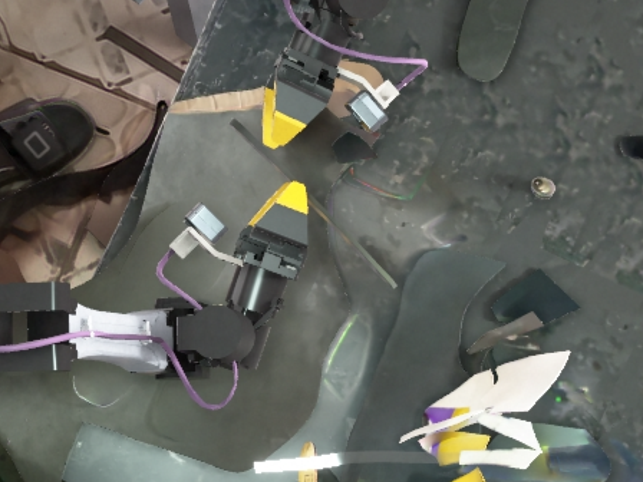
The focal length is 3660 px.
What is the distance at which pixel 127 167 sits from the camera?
190.80 inches

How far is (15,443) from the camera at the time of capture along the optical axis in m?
4.031

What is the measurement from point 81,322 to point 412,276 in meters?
0.444

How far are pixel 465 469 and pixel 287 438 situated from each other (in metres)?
0.199

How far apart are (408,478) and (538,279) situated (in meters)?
0.264

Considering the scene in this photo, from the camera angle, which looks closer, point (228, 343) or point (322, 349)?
point (228, 343)

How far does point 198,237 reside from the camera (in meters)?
3.859

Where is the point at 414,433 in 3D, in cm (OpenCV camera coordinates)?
(10.1, 21.0, 398.5)

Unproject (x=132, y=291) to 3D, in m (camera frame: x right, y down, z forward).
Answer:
(-0.209, 0.056, 4.047)

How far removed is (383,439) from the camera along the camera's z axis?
4022 mm

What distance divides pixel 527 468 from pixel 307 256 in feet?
1.104

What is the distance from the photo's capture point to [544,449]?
13.177 feet

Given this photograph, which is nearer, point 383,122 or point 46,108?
point 383,122

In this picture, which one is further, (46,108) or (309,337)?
(46,108)

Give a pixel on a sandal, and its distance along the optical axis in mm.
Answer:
(63, 124), 4861 mm

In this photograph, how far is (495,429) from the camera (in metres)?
3.914

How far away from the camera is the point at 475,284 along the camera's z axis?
4.004 meters

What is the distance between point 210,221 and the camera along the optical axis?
3860 millimetres
